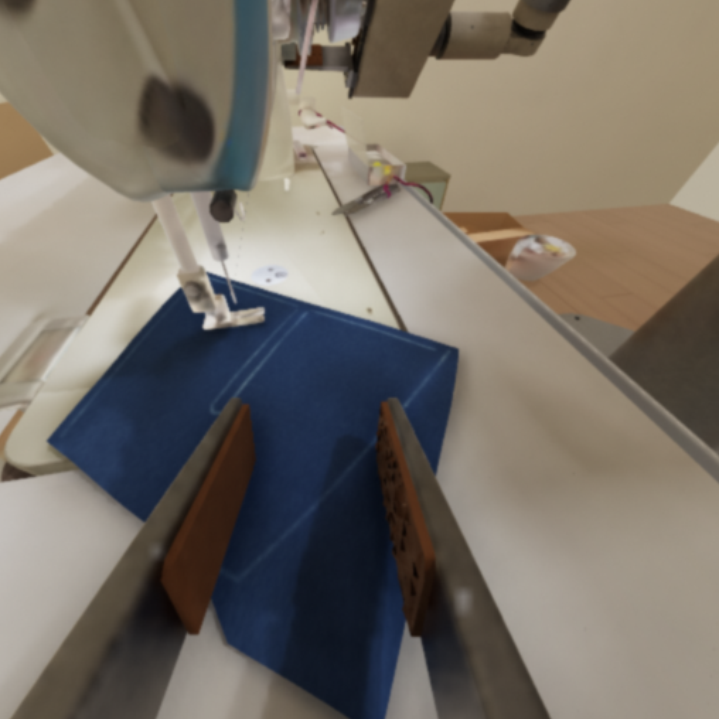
What is the depth value of the thread snips at pixel column 355, row 204?
26.0cm

Estimate the distance between the camera and the surface at column 380, row 10.
25.0cm

Estimate how far from the lens the surface at column 256, row 347 is.
13.2cm

distance camera the surface at column 238, row 571
8.4cm

Kindly provide the distance between the thread snips at pixel column 355, row 204 and the surface at column 256, row 347.
20.3cm

is the surface at column 430, row 37 more distant from the lens than the surface at column 37, row 412
Yes or no?
yes

Give the depth of the surface at column 371, row 712 relative to the camera.
7.4cm

Find the distance between the surface at column 94, row 704 and the camera.
3.7cm

